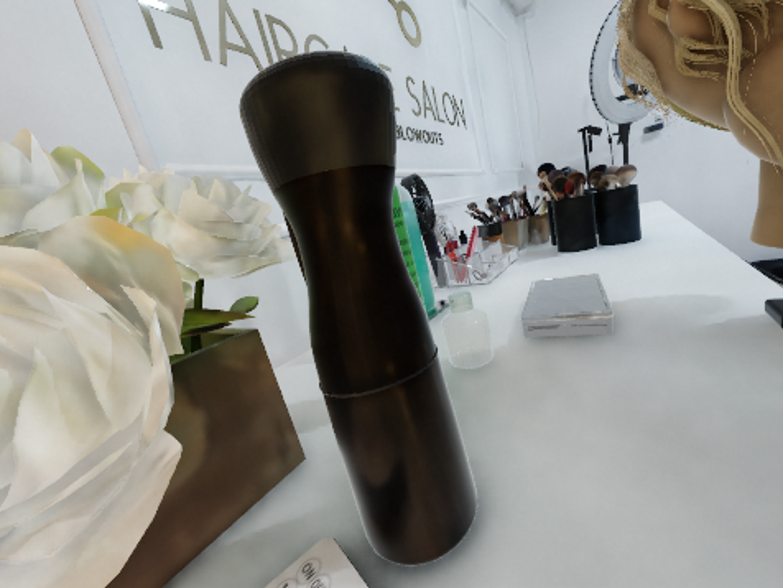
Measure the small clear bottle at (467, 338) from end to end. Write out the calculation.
True span ≈ 6.4 cm
Endpoints: (458, 291), (473, 367)
Span in the image = √((473 − 458)² + (367 − 291)²) = 77 px
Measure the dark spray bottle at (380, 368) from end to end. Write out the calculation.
True span ≈ 14.6 cm
Endpoints: (330, 169), (429, 562)
Span in the image = √((429 − 330)² + (562 − 169)²) = 405 px
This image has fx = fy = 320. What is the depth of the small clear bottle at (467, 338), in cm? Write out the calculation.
Distance from the camera = focal length × true span ÷ span in the image = 320 × 6.4 ÷ 77 = 26.6 cm
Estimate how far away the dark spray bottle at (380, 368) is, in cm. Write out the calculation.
Distance from the camera = focal length × true span ÷ span in the image = 320 × 14.6 ÷ 405 = 11.5 cm
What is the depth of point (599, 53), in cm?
111.0
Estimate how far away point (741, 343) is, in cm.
22.1
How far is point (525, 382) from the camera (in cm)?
23.2
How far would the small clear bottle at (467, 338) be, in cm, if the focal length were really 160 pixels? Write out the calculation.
Distance from the camera = focal length × true span ÷ span in the image = 160 × 6.4 ÷ 77 = 13.3 cm
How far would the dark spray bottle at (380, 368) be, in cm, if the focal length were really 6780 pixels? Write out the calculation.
Distance from the camera = focal length × true span ÷ span in the image = 6780 × 14.6 ÷ 405 = 244.4 cm
